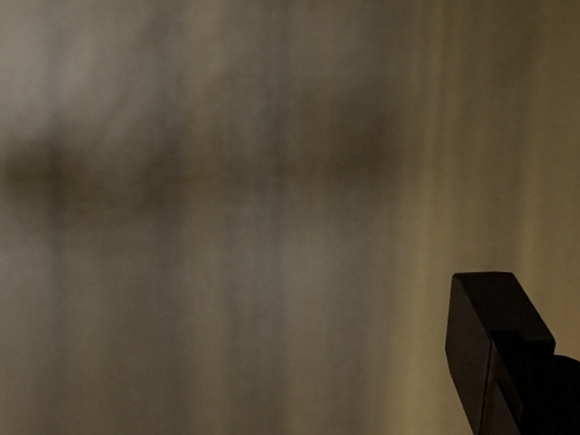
| the spot at (86, 155) camera range (mm) | 192 |
| the spot at (405, 107) z distance from camera (mm) | 201 |
| the spot at (35, 428) depth (from camera) (mm) | 206 |
